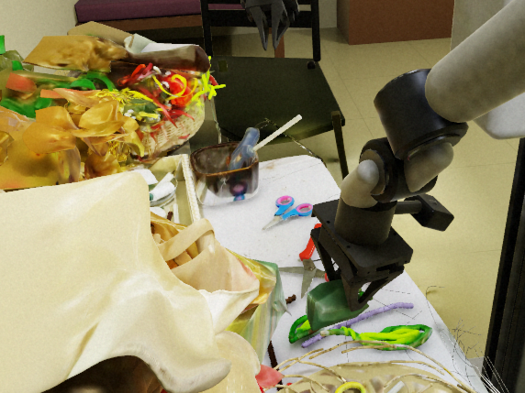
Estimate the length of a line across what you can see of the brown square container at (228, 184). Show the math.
True size ≈ 12.2 cm
Edges: (192, 179), (258, 166)
Size in pixels = √((258 - 192)² + (179 - 166)²) = 67 px
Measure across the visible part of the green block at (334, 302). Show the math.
True size ≈ 4.7 cm
Edges: (328, 281), (341, 322)
Size in pixels = √((341 - 328)² + (322 - 281)²) = 43 px
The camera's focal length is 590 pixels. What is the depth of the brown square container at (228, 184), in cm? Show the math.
Distance = focal length · true size / size in pixels = 590 · 12.2 / 67 = 107.4 cm
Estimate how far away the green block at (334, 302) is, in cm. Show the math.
Distance = focal length · true size / size in pixels = 590 · 4.7 / 43 = 64.5 cm
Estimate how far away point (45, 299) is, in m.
0.43
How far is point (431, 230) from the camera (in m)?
2.18
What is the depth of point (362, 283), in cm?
59.3
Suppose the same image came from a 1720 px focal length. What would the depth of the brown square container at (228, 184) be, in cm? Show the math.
Distance = focal length · true size / size in pixels = 1720 · 12.2 / 67 = 313.2 cm
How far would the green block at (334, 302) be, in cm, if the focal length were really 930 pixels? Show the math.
Distance = focal length · true size / size in pixels = 930 · 4.7 / 43 = 101.7 cm
